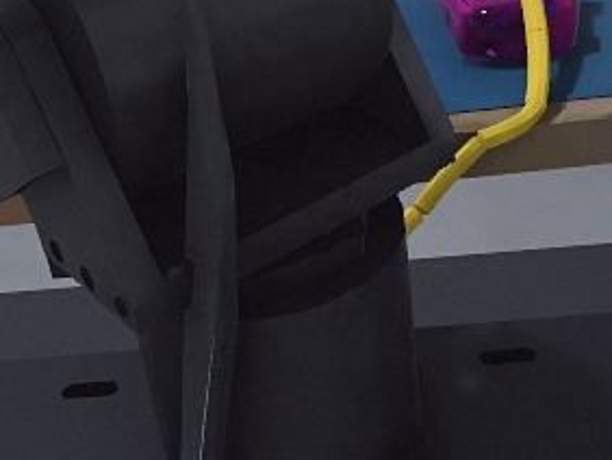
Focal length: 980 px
* **the point at [354, 222] vs the yellow bent strip at [537, 100] closest:** the point at [354, 222]
* **distance from the point at [354, 222] to the yellow bent strip at [537, 100]:** 22.3 cm
* **direct distance the point at [291, 226]–the point at [459, 422]:** 7.8 cm
* **farther target (the point at [459, 422], the point at [118, 246]):** the point at [459, 422]
* **the point at [558, 322] vs the point at [291, 226] farther:** the point at [558, 322]
